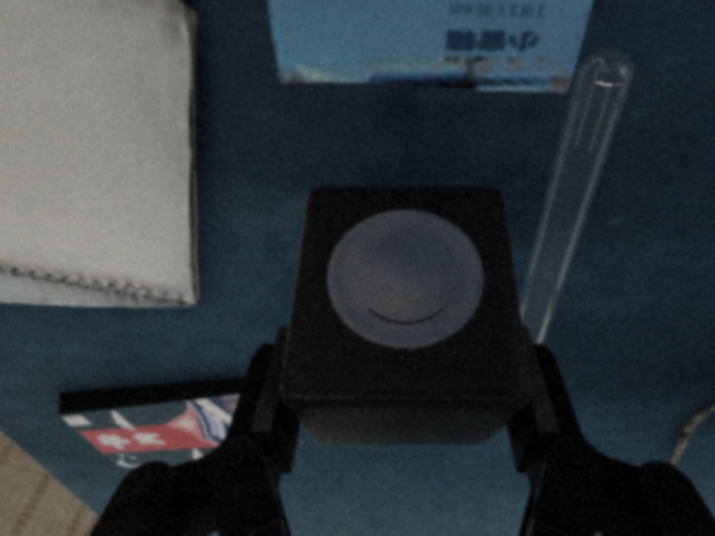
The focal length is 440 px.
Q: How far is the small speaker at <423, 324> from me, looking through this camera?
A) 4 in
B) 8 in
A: A
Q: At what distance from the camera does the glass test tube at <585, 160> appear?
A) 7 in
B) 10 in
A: A
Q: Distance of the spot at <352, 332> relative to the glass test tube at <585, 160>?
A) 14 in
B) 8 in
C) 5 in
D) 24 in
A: C
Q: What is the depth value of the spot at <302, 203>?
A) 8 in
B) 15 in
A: A
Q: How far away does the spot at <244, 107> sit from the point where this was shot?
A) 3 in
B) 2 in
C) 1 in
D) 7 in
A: D
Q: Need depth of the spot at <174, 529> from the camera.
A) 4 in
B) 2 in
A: A
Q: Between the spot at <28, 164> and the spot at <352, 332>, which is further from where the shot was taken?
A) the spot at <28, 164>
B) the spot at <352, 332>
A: A
